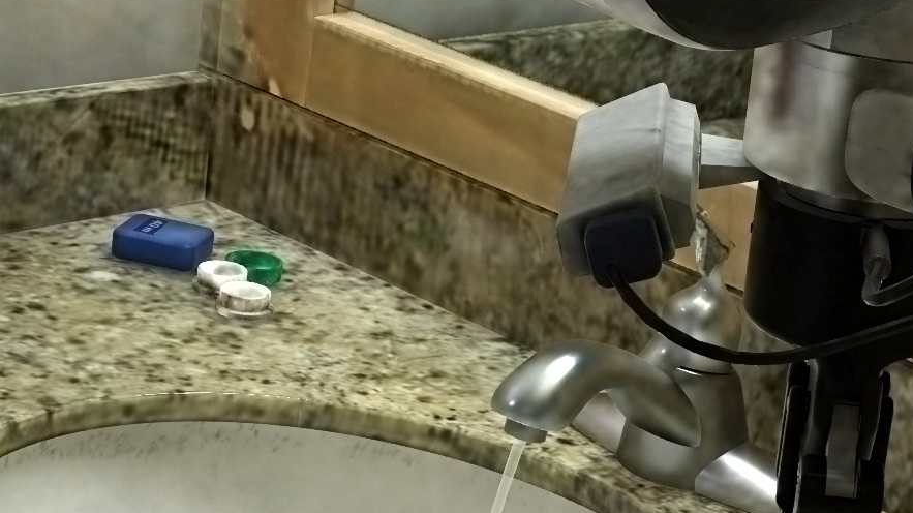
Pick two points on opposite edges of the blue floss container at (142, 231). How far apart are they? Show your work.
True span ≈ 5.9 cm
Edge pixels: (112, 232), (211, 253)
Span in pixels = √((211 − 112)² + (253 − 232)²) = 101 px
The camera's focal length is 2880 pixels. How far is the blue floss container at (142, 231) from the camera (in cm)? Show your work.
Distance from the camera = focal length × true span / span in pixels = 2880 × 5.9 / 101 = 168.2 cm
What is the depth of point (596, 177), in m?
0.921
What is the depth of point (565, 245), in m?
0.890
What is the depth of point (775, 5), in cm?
83.4
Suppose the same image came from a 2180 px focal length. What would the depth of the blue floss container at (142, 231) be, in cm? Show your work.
Distance from the camera = focal length × true span / span in pixels = 2180 × 5.9 / 101 = 127.3 cm
